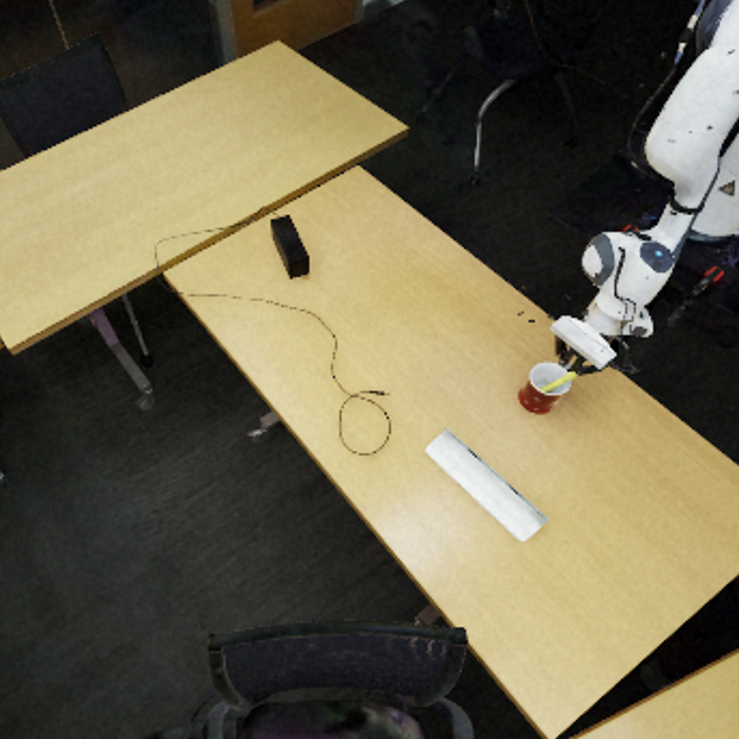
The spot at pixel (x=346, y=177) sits 1.9 m from the camera.
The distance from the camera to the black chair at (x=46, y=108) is 1.9 m.
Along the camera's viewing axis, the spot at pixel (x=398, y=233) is 1.8 m out.
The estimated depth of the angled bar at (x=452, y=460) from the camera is 1.3 m.
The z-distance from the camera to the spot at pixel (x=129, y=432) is 2.1 m.
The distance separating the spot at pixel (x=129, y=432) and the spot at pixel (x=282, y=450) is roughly 0.6 m.
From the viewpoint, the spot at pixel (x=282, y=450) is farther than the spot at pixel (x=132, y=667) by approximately 0.5 m.
